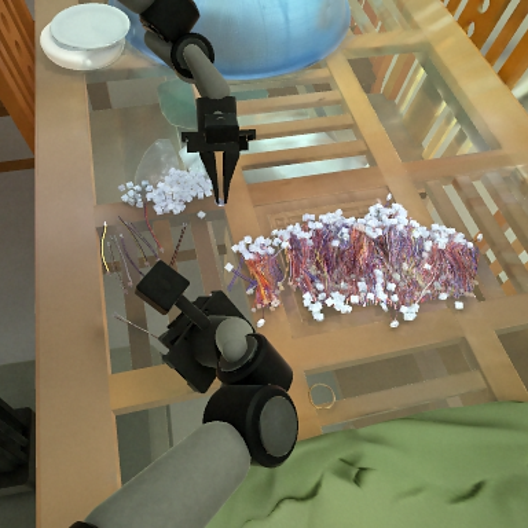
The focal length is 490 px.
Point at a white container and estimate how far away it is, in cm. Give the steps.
Pixel: (90, 59)
Opposite edges: (40, 43), (119, 56)
Size in the image = √((119 − 40)² + (56 − 43)²) = 80 px
Actual size ≈ 14.7 cm
Distance from the camera = focal length × actual size / size in the image = 490 × 14.7 / 80 = 90.0 cm
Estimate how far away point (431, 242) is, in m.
0.731
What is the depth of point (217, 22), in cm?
88.9
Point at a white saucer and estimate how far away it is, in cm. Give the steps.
Pixel: (95, 26)
Opposite edges: (49, 26), (128, 26)
Size in the image = 128 − 49 = 79 px
Actual size ≈ 14.9 cm
Distance from the camera = focal length × actual size / size in the image = 490 × 14.9 / 79 = 92.4 cm
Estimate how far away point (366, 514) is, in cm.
49.3
